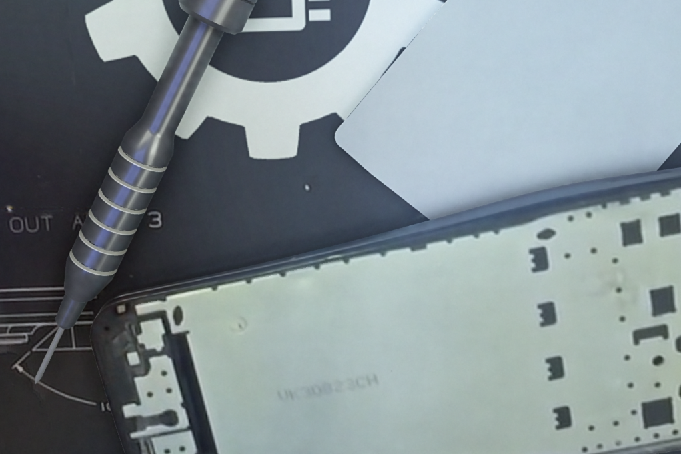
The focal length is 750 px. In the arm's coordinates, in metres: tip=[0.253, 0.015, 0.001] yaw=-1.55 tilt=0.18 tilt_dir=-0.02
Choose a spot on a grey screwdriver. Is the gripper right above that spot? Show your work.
Grey screwdriver: pixel (178, 83)
Spot straight below the gripper: (311, 232)
Offset right in the image ≈ -0.028 m
Offset up in the image ≈ 0.043 m
Image right, in the arm's axes = (cos(yaw), sin(yaw)) = (cos(-1.55), sin(-1.55)) = (0.021, -1.000)
Image up, in the arm's axes = (-sin(yaw), cos(yaw)) = (1.000, 0.021)
Move = offset right × image right + offset up × image up = -0.028 × (0.021, -1.000) + 0.043 × (1.000, 0.021) = (0.042, 0.029) m
Target = tip + move = (0.253, 0.015) + (0.042, 0.029) = (0.295, 0.044) m
Length of the move = √(0.042² + 0.029²) = 0.051 m
Lined up (within 0.02 m)? 0.051 ≥ 0.02, so no
